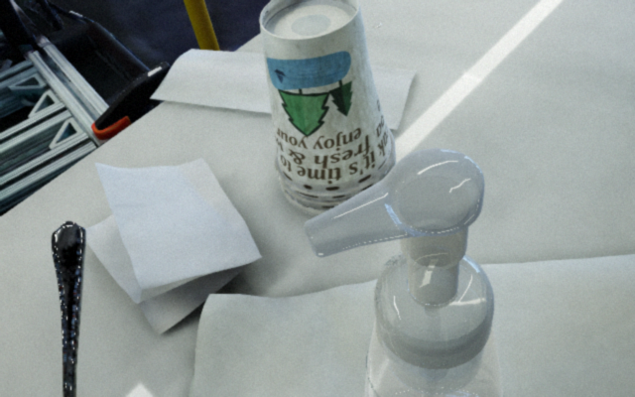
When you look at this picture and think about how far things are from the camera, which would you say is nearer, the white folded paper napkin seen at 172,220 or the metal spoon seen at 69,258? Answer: metal spoon
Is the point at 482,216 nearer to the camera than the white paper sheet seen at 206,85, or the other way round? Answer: point at 482,216
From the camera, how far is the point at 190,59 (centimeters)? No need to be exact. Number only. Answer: 55
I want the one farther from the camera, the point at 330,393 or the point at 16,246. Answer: point at 16,246
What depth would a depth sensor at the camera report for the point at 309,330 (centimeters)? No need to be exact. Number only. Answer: 33
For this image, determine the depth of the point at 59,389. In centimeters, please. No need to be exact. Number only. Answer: 34
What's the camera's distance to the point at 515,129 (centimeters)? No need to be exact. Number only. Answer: 43
